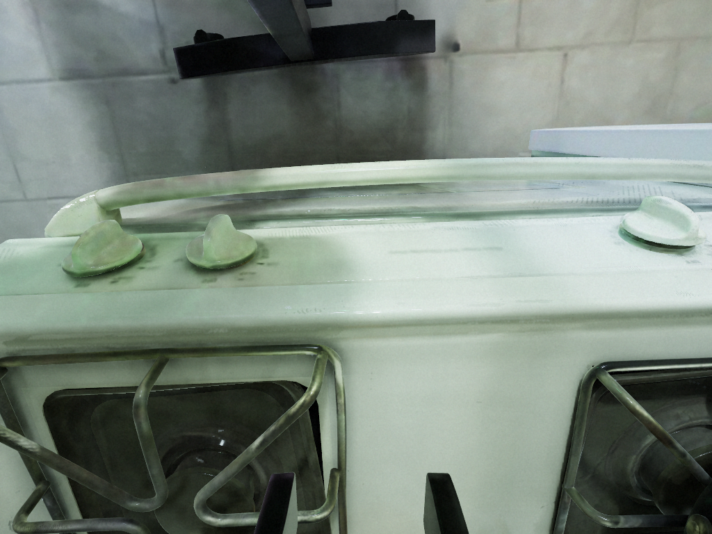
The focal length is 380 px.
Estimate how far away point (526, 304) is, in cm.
23.1
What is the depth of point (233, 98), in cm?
102.2
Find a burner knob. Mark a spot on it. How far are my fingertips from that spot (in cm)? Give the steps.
Where the fingertips would meet: pixel (359, 492), depth ~ 12.0 cm
Burner knob: pixel (678, 228), depth ~ 27.1 cm
Forward = object depth - fingertip depth = 27.1 - 12.0 = 15.1 cm
Right of the fingertips ~ 23.1 cm
Down from the fingertips ~ -10.0 cm
Straight-line distance = sqrt(forward**2 + right**2 + down**2) = sqrt(15.1**2 + 23.1**2 + (-10.0)**2) = 29.4 cm
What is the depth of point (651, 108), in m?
1.055
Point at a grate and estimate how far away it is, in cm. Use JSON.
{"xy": [36, 452], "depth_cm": 21.5}
